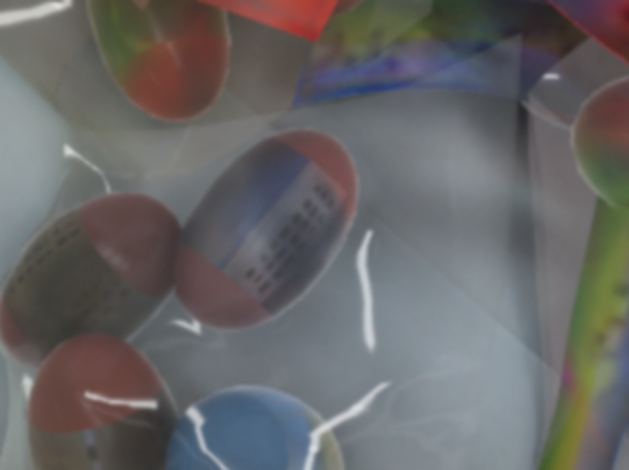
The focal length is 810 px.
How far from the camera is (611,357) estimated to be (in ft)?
0.547

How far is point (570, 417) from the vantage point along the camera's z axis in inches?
7.20

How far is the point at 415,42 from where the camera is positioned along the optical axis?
0.169 metres

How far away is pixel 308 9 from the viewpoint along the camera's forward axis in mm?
128

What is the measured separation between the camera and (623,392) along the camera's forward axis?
165 millimetres

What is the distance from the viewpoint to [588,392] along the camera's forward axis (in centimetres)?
17.5

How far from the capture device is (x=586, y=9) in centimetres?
12.3
